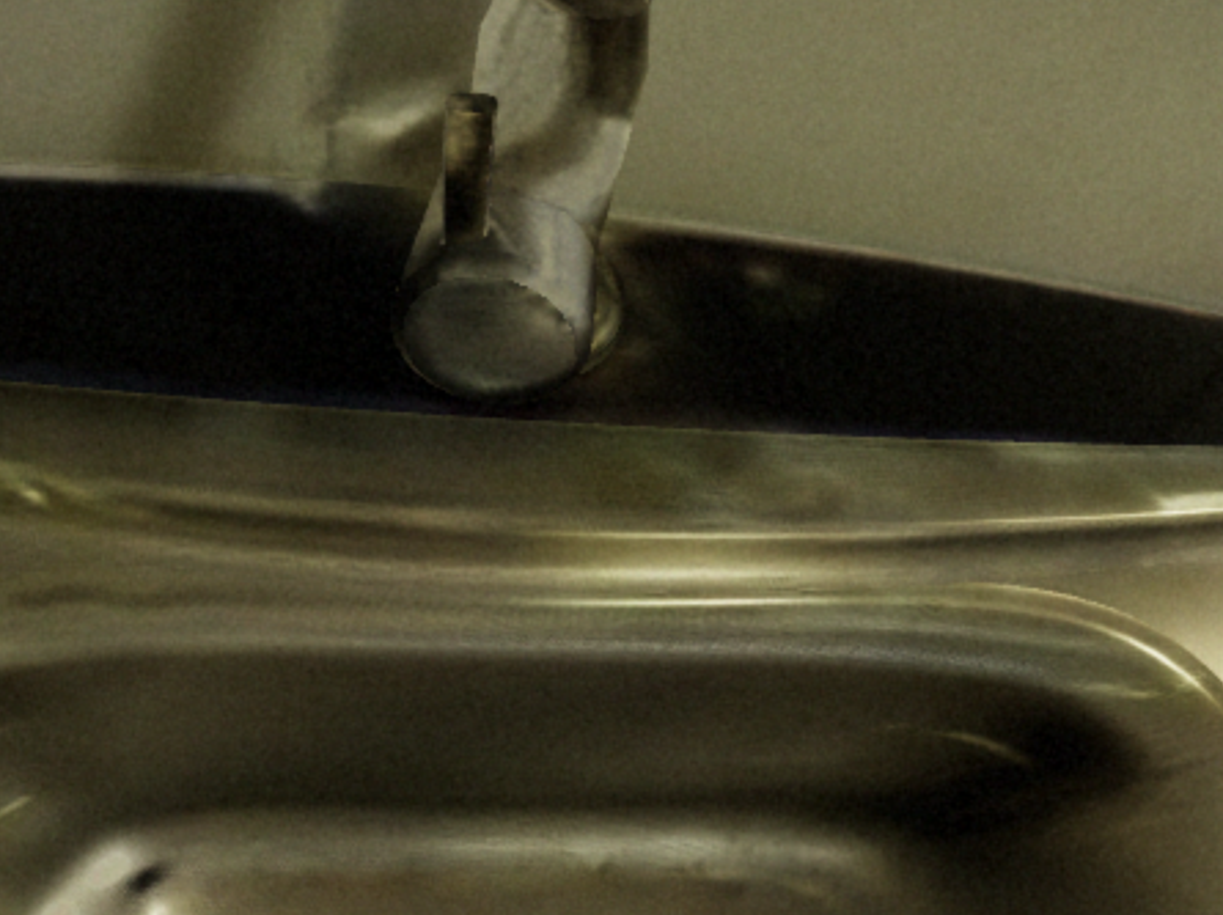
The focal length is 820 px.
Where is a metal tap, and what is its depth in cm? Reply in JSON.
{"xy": [460, 314], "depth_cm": 14.2}
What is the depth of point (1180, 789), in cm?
19.0
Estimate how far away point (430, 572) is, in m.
0.164
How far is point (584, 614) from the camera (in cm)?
17.0
